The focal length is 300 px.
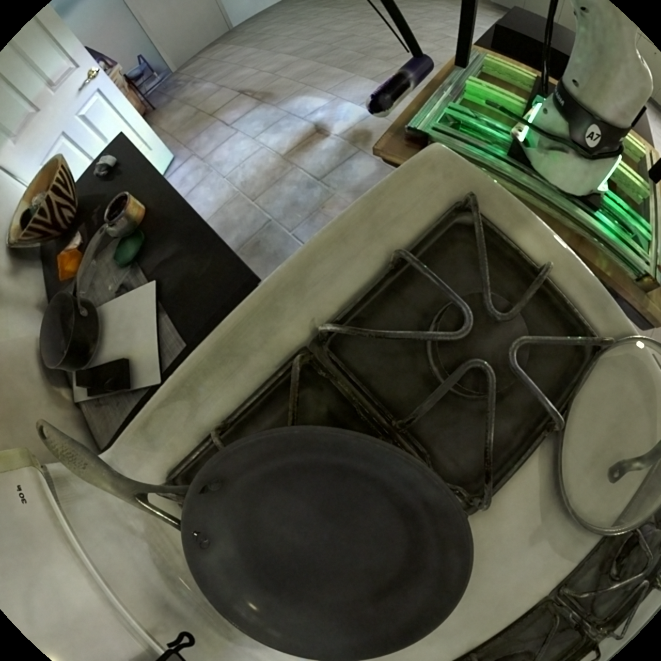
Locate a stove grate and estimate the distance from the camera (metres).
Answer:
(490, 421), 0.194 metres

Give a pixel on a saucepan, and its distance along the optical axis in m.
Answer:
(80, 327), 0.441 m

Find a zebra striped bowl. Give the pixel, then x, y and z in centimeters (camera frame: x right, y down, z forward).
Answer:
(19, 234), at (-98.5, -30.4, 53.6)

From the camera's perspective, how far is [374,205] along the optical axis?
0.273 metres

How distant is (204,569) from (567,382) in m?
0.373

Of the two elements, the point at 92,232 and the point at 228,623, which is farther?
the point at 92,232

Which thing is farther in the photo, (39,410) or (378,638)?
(39,410)

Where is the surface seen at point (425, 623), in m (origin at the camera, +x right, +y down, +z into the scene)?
(0.070, 0.214, 0.134)

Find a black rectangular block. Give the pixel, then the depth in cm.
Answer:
[91, 379], 46.1 cm

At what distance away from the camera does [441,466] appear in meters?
0.242

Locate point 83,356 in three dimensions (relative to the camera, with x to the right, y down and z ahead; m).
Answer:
(-0.502, 0.053, 0.458)

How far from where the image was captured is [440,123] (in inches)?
15.02

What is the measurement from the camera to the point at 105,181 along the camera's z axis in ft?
2.108

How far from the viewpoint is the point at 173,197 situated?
0.556 m

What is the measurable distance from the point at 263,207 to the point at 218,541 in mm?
1456

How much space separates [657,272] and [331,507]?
0.591 meters

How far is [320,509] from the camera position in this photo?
0.648 ft

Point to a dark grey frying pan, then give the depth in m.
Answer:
(336, 520), 0.194 m

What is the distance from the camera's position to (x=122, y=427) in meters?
0.474

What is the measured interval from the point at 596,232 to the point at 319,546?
539mm

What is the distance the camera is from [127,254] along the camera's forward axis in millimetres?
541

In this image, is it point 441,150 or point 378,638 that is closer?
point 378,638
